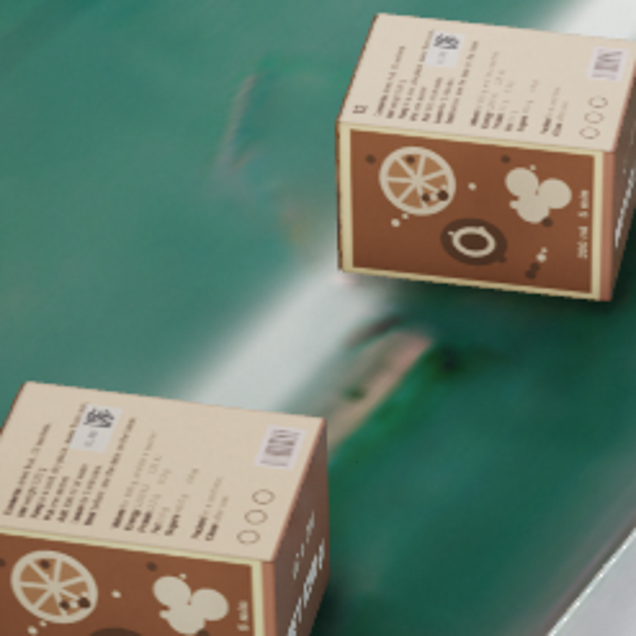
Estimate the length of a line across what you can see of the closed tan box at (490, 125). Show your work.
True size ≈ 10.0 cm
Opposite edges: (473, 285), (502, 25)
Apparent size = √((502 − 473)² + (285 − 25)²) = 262 px
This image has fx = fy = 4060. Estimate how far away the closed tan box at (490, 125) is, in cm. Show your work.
Distance = focal length × true size / apparent size = 4060 × 10.0 / 262 = 155.0 cm
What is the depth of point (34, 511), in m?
1.31
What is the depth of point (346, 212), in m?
1.51
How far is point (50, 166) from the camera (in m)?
1.58
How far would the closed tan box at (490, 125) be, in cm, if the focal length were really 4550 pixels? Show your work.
Distance = focal length × true size / apparent size = 4550 × 10.0 / 262 = 173.7 cm
